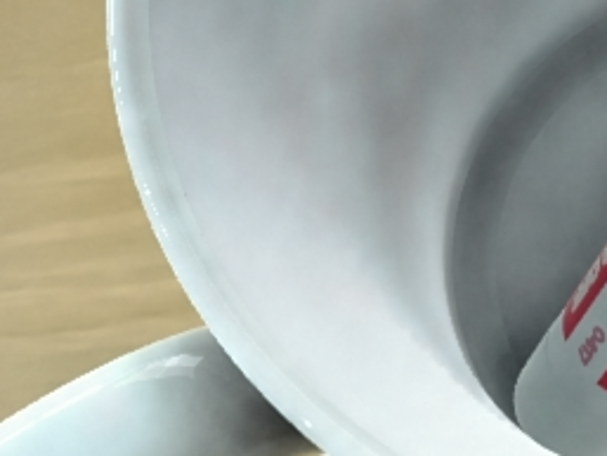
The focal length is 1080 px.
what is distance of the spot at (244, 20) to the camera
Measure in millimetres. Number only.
90
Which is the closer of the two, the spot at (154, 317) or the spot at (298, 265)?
spot at (298, 265)
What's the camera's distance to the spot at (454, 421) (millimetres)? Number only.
74
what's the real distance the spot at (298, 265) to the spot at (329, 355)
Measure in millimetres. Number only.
9
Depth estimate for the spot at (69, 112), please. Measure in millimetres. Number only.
198
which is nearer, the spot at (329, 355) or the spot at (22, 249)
spot at (329, 355)
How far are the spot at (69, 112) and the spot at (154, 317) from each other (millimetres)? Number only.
40
